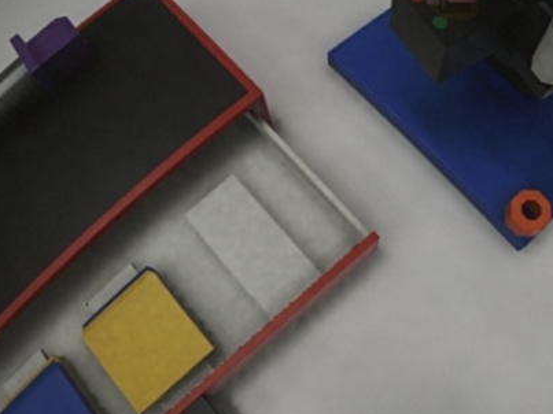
How far away from the viewer does the yellow blue square tile at (x=126, y=340) sit, in cm? Answer: 24.6 cm
How far away from the viewer does the spot at pixel (x=424, y=326) sit, in cm? Answer: 25.1 cm
How far away from the viewer does the spot at pixel (x=143, y=114) sit, in cm? Answer: 25.7 cm
How far away from the viewer does the spot at pixel (x=136, y=302) sit, in cm? Answer: 25.1 cm
How far away from the viewer does the spot at pixel (x=399, y=196) sit, in cm? Answer: 27.2 cm
How far away from the viewer does the spot at pixel (x=501, y=163) sit, in cm? Answer: 25.7 cm
